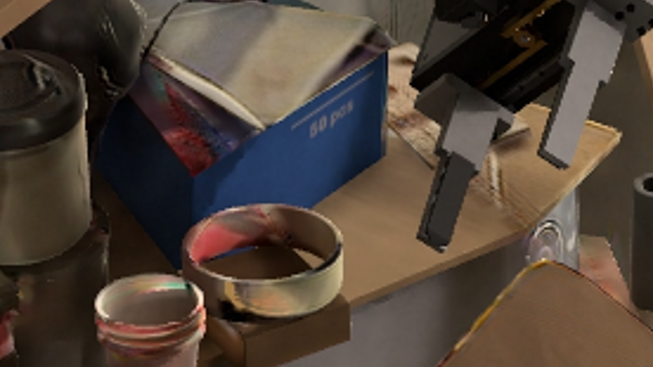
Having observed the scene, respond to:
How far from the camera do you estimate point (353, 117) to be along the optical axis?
1942 mm

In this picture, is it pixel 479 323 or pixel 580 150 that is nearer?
pixel 479 323

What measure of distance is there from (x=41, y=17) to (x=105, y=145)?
11.4 cm

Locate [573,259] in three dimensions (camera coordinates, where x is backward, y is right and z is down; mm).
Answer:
(-2017, 127, 39)

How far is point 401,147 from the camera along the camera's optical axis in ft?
6.524

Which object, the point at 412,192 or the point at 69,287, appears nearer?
the point at 69,287

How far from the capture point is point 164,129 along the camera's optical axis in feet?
6.143

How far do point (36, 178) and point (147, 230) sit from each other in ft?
0.455

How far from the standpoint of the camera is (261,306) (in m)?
1.807

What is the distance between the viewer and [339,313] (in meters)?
1.829

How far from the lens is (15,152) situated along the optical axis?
1.781 meters

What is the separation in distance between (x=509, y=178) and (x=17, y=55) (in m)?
0.276

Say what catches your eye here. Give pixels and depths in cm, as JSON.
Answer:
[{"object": "pinkish cup", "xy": [162, 306], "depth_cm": 178.2}, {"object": "cream tape roll", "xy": [237, 230], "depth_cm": 186.4}]

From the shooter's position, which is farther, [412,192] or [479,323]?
[412,192]

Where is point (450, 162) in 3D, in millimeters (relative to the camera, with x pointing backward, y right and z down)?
(-1686, 53, -9)

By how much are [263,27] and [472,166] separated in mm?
271

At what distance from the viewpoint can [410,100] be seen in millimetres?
2025

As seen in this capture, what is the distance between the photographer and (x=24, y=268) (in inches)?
71.48
